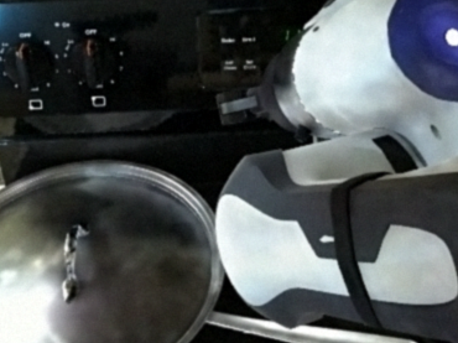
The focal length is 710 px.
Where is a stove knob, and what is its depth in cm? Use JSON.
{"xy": [95, 68], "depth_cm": 77.7}
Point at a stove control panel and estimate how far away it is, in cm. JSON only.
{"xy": [270, 22], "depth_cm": 79.2}
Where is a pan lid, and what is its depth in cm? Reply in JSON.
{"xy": [35, 258], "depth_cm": 75.8}
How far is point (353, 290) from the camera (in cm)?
30.0
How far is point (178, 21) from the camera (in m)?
0.79
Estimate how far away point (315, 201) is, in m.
0.32
